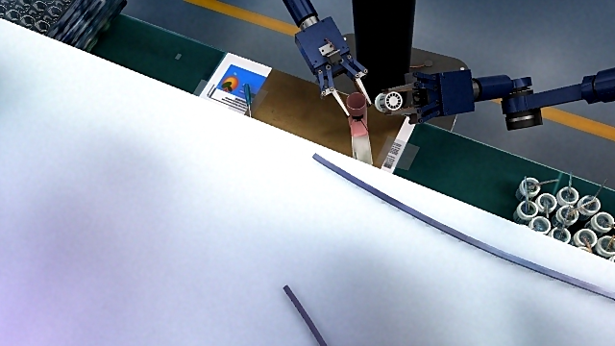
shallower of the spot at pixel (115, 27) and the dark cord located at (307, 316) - the dark cord located at (307, 316)
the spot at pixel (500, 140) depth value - 193cm
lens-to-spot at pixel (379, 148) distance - 111cm
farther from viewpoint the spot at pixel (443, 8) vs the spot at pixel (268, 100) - the spot at pixel (443, 8)
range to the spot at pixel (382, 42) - 127cm
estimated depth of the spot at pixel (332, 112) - 116cm
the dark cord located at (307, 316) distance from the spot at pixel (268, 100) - 79cm
